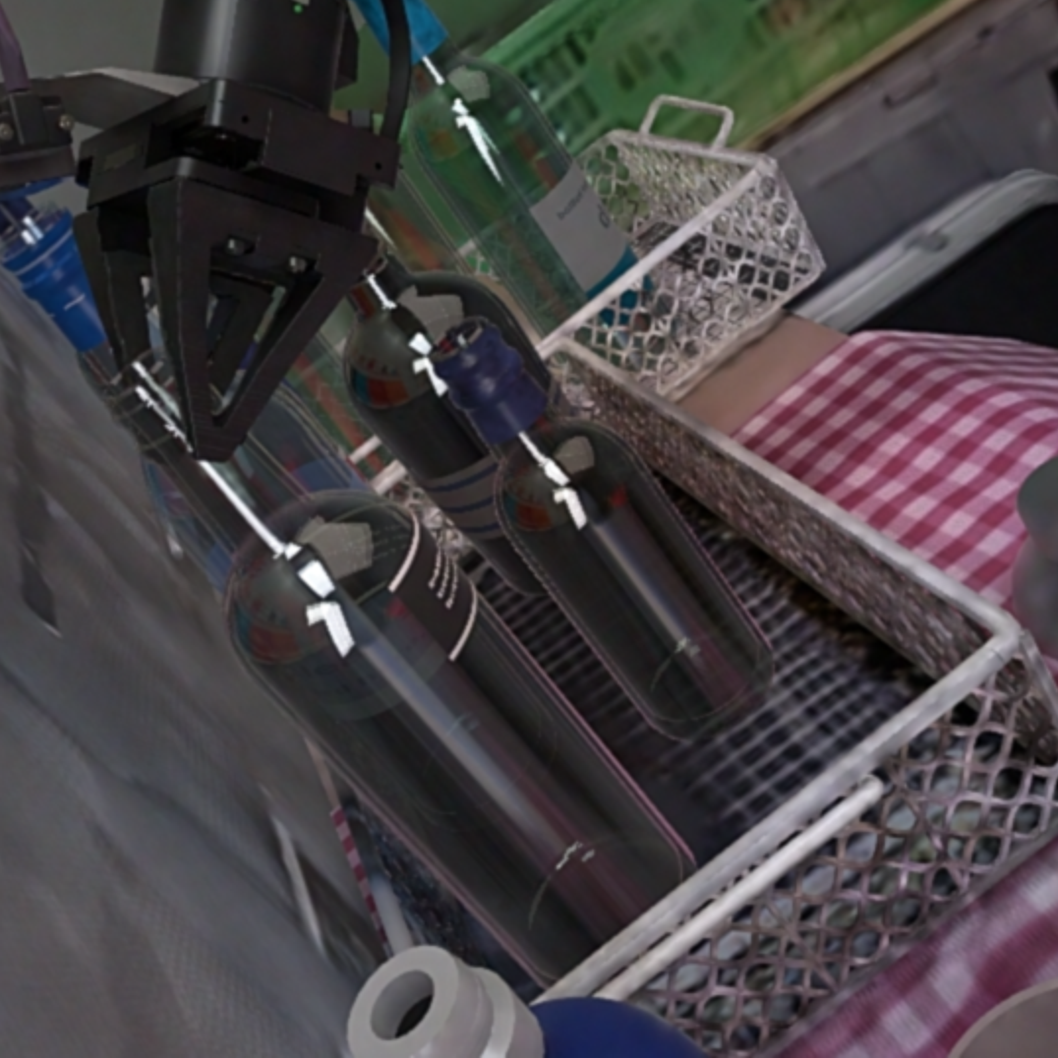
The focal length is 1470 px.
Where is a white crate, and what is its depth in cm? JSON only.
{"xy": [726, 154], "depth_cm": 85.2}
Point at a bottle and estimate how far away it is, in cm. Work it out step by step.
Location: (352, 618)
Opposite edges: (288, 719), (465, 574)
Size in the image = sqrt((465 - 288)^2 + (719 - 574)^2) = 229 px
Real size: about 7.4 cm
Distance = focal length * real size / size in the image = 1470 * 7.4 / 229 = 47.5 cm
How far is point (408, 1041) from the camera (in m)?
0.304
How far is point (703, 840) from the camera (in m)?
0.565
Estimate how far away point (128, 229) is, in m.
0.462
